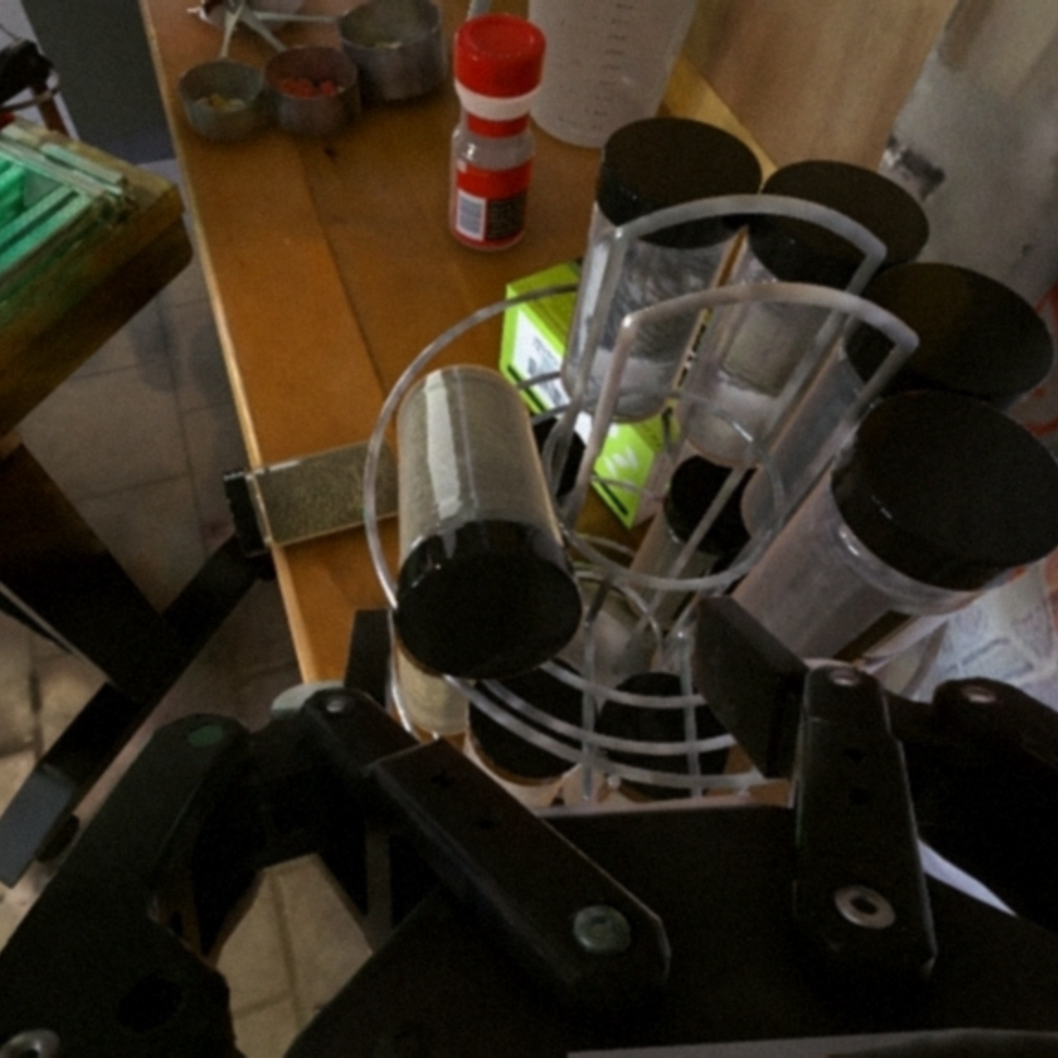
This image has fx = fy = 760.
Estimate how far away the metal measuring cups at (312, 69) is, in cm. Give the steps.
Actual size ≈ 19.8 cm
Opposite edges: (187, 69), (446, 69)
Apparent size = 446 − 187 = 259 px
Distance from the camera = focal length × actual size / apparent size = 760 × 19.8 / 259 = 58.1 cm
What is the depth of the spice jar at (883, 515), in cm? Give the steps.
Actual size ≈ 4.1 cm
Opposite edges: (830, 468), (975, 598)
Apparent size = √((975 − 830)² + (598 − 468)²) = 195 px
Distance from the camera = focal length × actual size / apparent size = 760 × 4.1 / 195 = 16.0 cm
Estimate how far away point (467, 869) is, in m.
0.08
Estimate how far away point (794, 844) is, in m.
0.09
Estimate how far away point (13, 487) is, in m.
0.71
